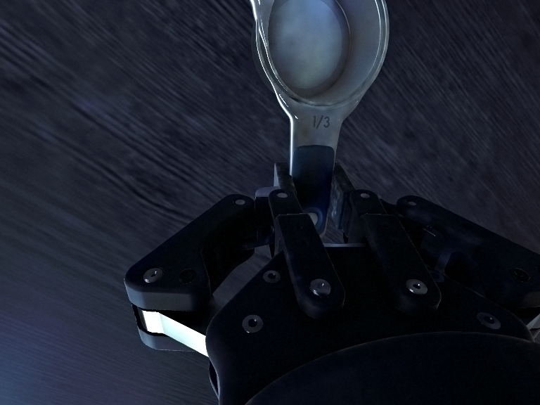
Prompt: Checking: how far is the measuring cup near (x=309, y=159) from the surface at (x=46, y=327), in cm?
Response: 25.4

Prompt: i need the depth for the measuring cup near (x=309, y=159)
In cm, please.
Response: 14.8

Prompt: Work out how far the surface at (x=435, y=11) is from the camera's viewpoint. In cm, please.
Response: 21.5

Prompt: Tell me the depth offset from the surface at (x=218, y=62) to the surface at (x=46, y=327). In cm, please.
Response: 4.0

Prompt: Please tell me the depth of the surface at (x=128, y=349) as seen from the camera. In cm, please.
Response: 26.1

